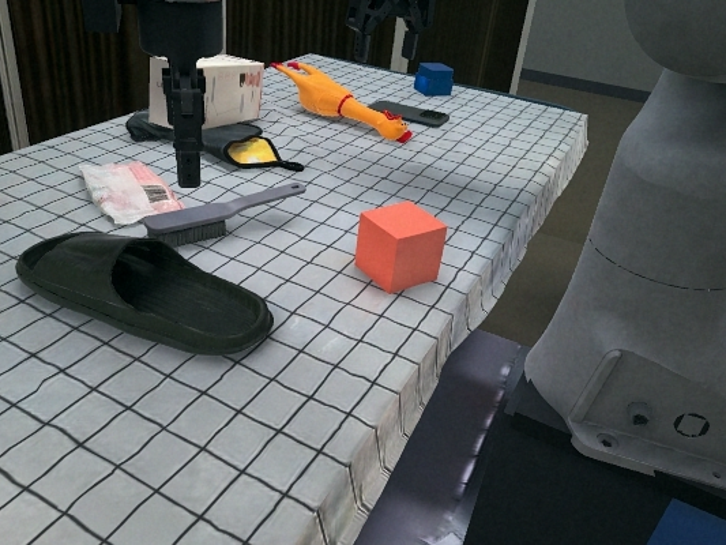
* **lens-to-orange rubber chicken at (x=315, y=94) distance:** 113.9 cm.
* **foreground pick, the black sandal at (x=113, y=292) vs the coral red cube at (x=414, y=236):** The black sandal.
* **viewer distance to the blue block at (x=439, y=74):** 134.1 cm.
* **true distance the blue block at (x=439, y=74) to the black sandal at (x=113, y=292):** 99.3 cm.
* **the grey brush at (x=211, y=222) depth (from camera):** 71.7 cm.
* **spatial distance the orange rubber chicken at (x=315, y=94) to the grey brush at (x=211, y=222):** 50.9 cm.
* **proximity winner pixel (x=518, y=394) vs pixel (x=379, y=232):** Pixel (x=518, y=394).
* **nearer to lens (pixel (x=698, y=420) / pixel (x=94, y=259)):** Pixel (x=698, y=420).
